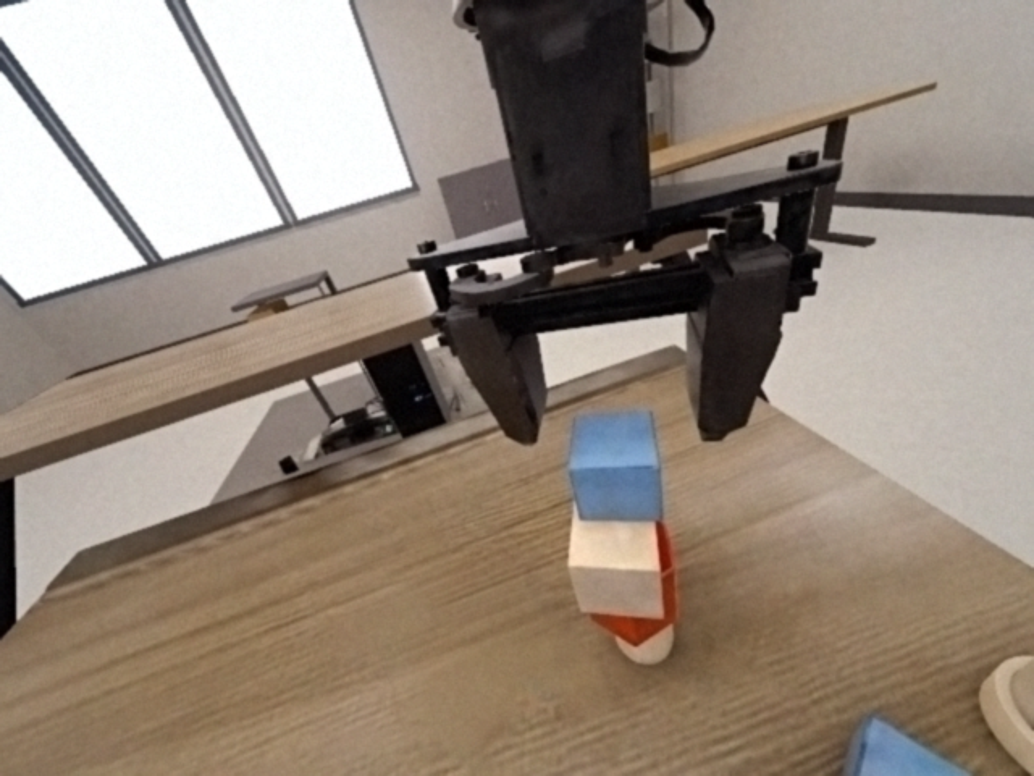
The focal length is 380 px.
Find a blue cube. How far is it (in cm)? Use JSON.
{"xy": [630, 458], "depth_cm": 12.2}
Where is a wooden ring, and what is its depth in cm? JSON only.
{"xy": [1020, 741], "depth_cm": 12.7}
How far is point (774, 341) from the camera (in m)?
0.089
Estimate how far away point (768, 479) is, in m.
0.247
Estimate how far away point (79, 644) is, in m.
0.272
